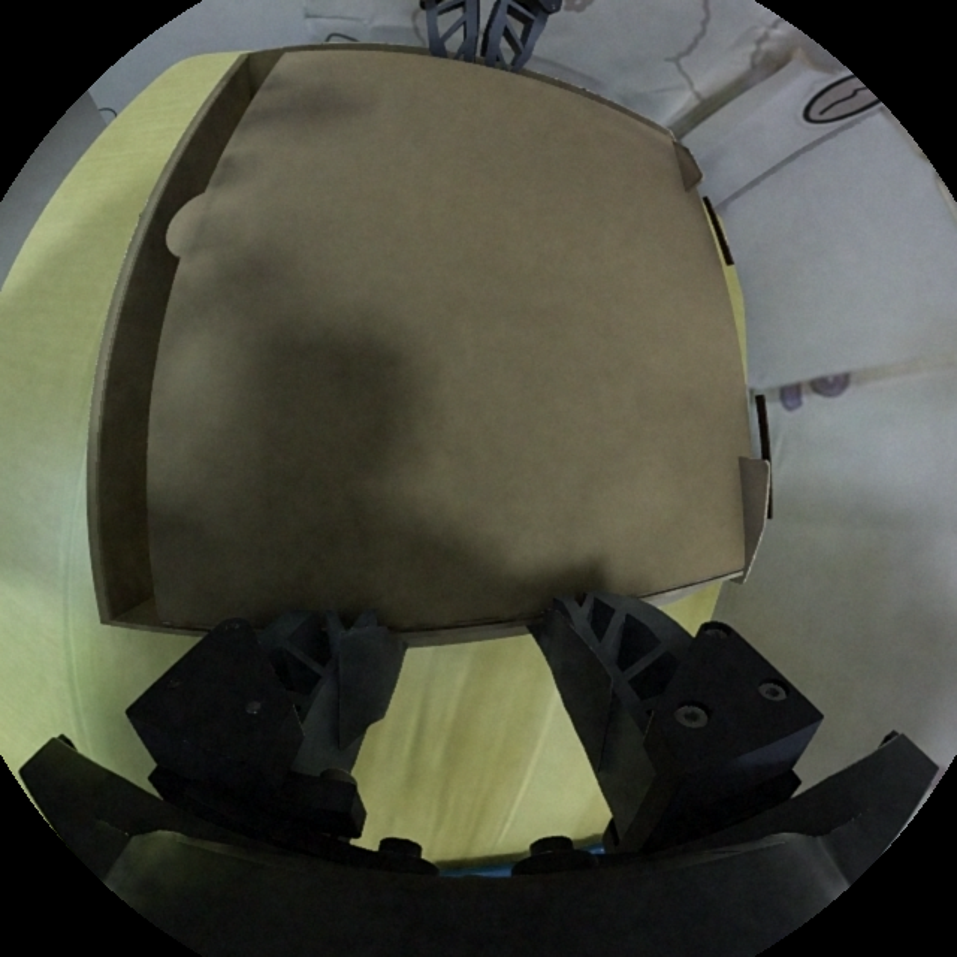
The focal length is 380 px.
Operator: Operator question: is the surface at (603,256) to the gripper's left in this view?
Robot: No.
Operator: How far from the tips of my gripper is the surface at (711,323), in centimeters? Digits only.
Robot: 13.7
Operator: What is the depth value of the surface at (592,157), in centimeters? Digits only.
Robot: 10.8
Operator: i need the depth for the surface at (603,256)
(Unit: centimeters) Digits only.
Robot: 10.6
Operator: How far to the left or right of where the gripper is pointing is the surface at (592,157), in centimeters? Digits only. Use signs: + is right.
Robot: +4.7
